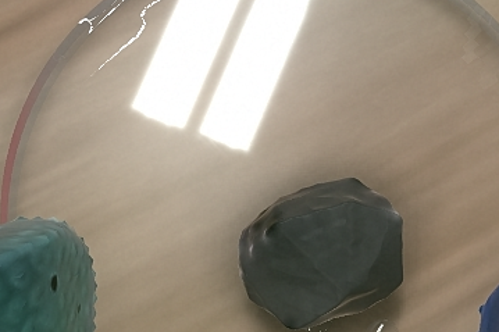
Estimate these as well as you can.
Please check if the fingers are aligned to the spot at (14, 31) within 0.9 inches. Return JSON.
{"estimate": false}
Advance the TCP 2 inches along its approach direction: would it remain short of the grey mineral at pixel (345, 264)? Return JSON.
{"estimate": false}
Is the closest approach of the TCP's axis to the grey mineral at pixel (345, 264) within 0.4 inches? Return JSON.
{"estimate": false}
